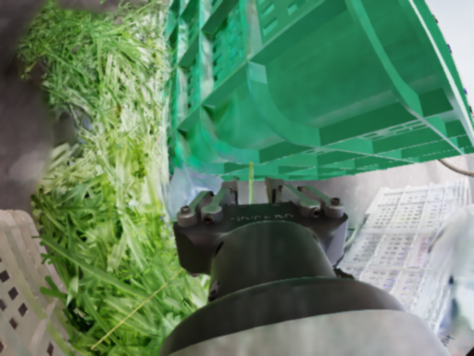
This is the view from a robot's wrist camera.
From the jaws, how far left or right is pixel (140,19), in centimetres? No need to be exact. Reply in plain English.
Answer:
The arm's lateral step to align the jaws with pixel (140,19) is 19 centimetres left.
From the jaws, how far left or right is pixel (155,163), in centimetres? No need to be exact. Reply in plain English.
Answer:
The arm's lateral step to align the jaws with pixel (155,163) is 11 centimetres left.
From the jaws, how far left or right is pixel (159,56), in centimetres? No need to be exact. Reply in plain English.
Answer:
The arm's lateral step to align the jaws with pixel (159,56) is 15 centimetres left.
